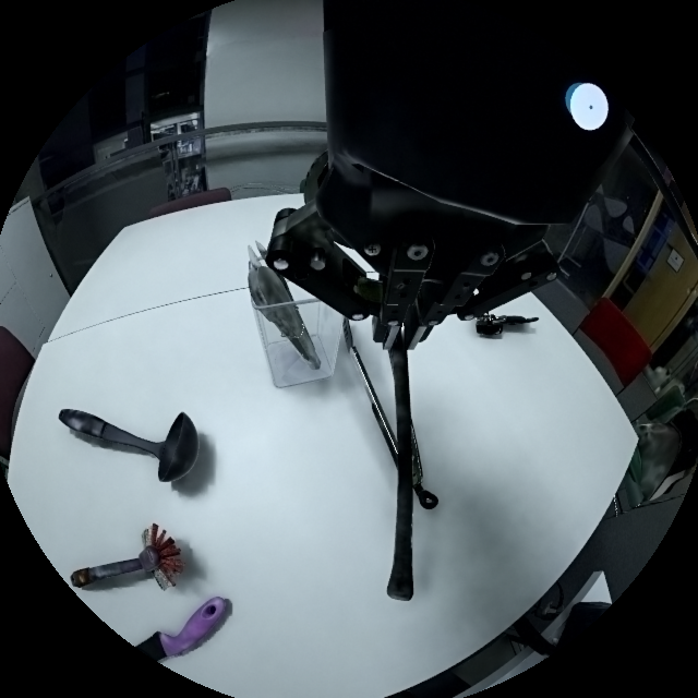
(1) what depth is the red bristled utensil at pixel (163, 563) at
Solution: That's 14.3 centimetres.
(2) Straight-line distance, the black ladle at pixel (179, 447) to the black can opener at pixel (503, 320)?
Solution: It comes to 63.8 centimetres.
(3) 9 centimetres — is the purple handled utensil at pixel (217, 601) closer than that to the camera? Reply YES or NO.
Solution: NO
(4) Checking: how far is the point at (393, 317) from my camera right now?
Solution: Roughly 12.1 centimetres.
(5) whether the black ladle at pixel (179, 447) is farther from the viewer than the black can opener at pixel (503, 320)
Reply YES or NO.
Solution: NO
(6) Can you tell me whether the red chair at pixel (605, 322) or the point at (139, 257) is closer to the camera?
Solution: The point at (139, 257), I think.
